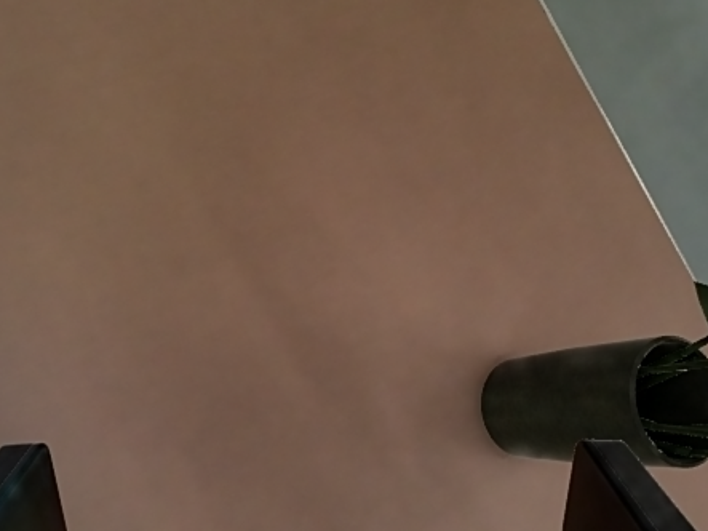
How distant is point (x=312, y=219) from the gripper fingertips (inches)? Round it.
About 17 inches from point (x=312, y=219).
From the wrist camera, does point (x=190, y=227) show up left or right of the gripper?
Left, no doubt.
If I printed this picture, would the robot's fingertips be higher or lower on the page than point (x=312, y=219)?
In the picture, the robot's fingertips appear lower than point (x=312, y=219).
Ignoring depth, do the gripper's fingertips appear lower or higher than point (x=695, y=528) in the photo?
In the photo, the gripper's fingertips appear higher than point (x=695, y=528).
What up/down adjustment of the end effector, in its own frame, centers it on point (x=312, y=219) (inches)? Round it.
In the gripper frame, the vertical correction needed to align with point (x=312, y=219) is 3 inches down.
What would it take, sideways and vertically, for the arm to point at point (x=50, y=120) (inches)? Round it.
Move the gripper 8 inches left and 1 inch up.
